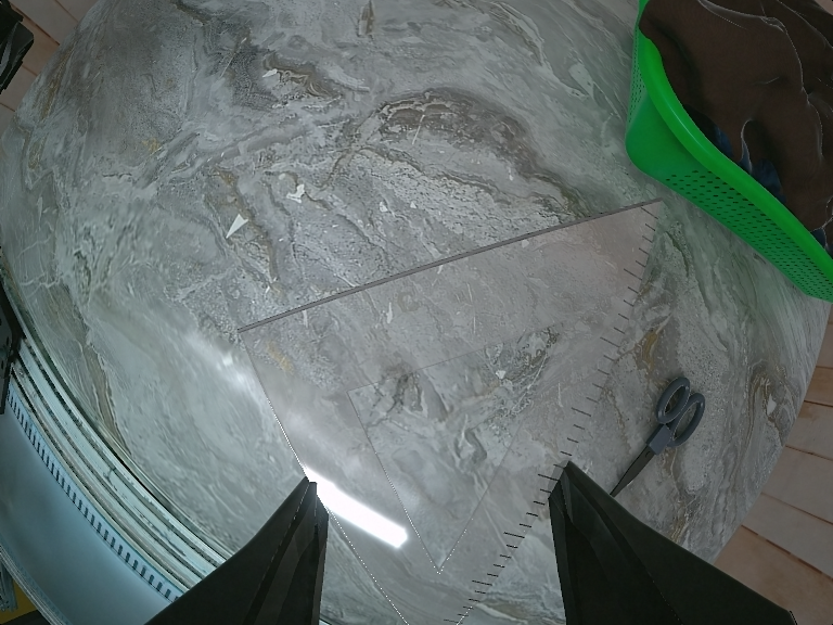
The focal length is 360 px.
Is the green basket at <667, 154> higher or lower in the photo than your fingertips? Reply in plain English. The green basket at <667, 154> is higher in the photo.
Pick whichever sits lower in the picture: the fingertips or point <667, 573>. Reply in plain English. Point <667, 573> is lower in the picture.
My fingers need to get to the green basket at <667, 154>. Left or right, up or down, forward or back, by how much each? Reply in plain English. It needs 0.157 meters to the right, 0.099 meters up and 0.135 meters forward.
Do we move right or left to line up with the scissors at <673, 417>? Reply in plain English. My answer: right.
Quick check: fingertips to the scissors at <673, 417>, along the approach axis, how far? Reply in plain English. Approximately 0.090 meters.
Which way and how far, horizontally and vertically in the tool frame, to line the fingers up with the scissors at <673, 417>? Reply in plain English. To center the scissors at <673, 417> on the tool axis, the gripper moves 0.189 meters to the right and 0.079 meters down.
